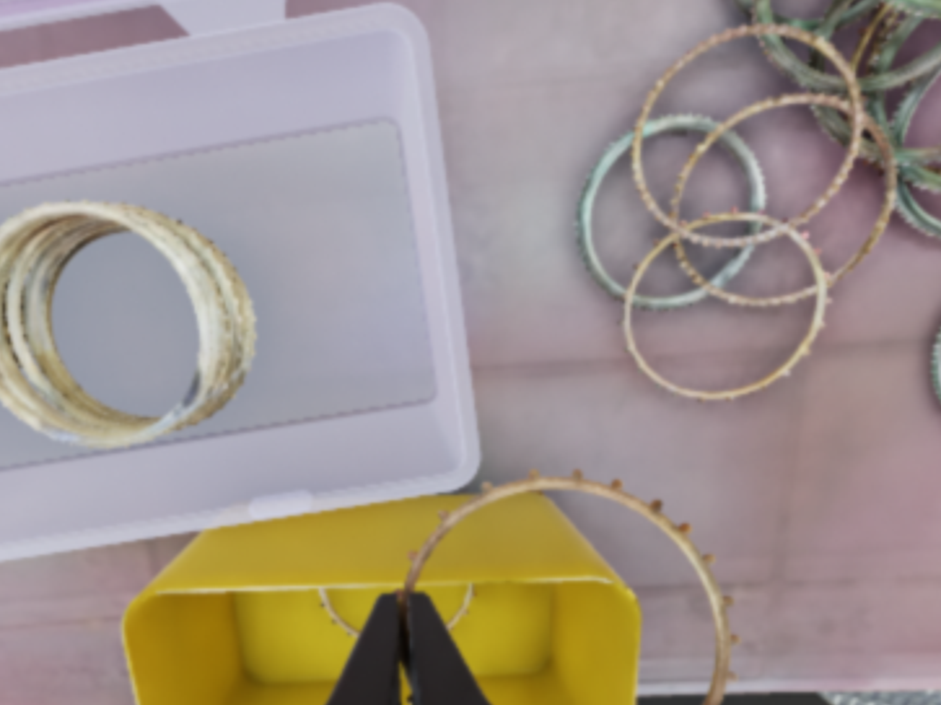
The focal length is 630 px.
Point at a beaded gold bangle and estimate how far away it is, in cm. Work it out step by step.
Pixel: (851, 86)
Endpoints: (686, 52), (808, 215)
Apparent size = √((808 - 686)² + (215 - 52)²) = 204 px
Physical size ≈ 5.5 cm
Depth = focal length × physical size / apparent size = 630 × 5.5 / 204 = 17.0 cm
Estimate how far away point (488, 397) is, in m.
0.209
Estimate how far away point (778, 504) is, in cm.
21.7
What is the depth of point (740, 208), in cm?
19.0
